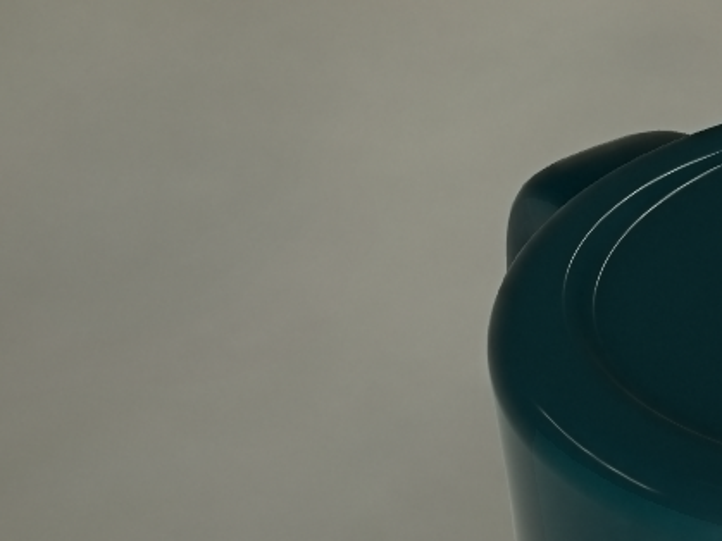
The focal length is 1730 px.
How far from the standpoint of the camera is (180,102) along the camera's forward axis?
0.512 m

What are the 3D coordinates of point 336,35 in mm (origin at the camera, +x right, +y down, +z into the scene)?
(-8, -74, 541)

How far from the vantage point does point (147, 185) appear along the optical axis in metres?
0.462

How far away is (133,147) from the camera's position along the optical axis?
1.599 feet

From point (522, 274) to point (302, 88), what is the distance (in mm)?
325

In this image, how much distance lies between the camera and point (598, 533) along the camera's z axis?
15.6cm

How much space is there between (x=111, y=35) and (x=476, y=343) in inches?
10.38

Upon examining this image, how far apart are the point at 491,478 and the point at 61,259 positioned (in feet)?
0.516

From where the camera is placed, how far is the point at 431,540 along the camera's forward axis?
0.987 ft

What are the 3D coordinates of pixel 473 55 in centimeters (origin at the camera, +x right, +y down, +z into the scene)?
(3.3, -6.3, 50.4)

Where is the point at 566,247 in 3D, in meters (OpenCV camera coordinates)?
(0.023, -0.003, 0.189)

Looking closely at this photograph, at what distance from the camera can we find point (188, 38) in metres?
0.562

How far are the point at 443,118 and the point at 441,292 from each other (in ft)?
0.323

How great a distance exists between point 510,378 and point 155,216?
11.13 inches

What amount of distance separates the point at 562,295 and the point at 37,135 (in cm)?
35.1

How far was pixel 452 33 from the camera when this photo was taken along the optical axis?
1.719 ft

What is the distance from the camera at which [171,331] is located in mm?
386

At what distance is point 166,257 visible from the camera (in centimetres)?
42.0

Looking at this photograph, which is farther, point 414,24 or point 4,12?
point 4,12
